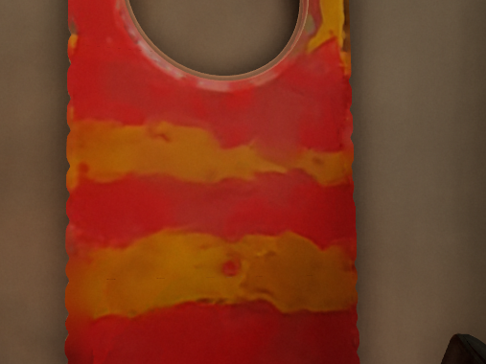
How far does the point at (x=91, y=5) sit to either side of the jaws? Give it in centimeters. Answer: left 2.8
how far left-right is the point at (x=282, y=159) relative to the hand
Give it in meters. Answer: right 0.019
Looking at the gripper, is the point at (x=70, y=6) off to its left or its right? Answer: left
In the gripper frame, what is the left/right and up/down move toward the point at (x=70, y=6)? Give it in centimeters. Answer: left 3.3 / up 5.5
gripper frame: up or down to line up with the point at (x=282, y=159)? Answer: up
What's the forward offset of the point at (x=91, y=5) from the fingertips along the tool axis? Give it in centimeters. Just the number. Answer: 5.9
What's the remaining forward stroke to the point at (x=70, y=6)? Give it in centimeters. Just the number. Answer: 5.7
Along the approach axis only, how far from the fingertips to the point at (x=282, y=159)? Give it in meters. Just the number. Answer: 0.047
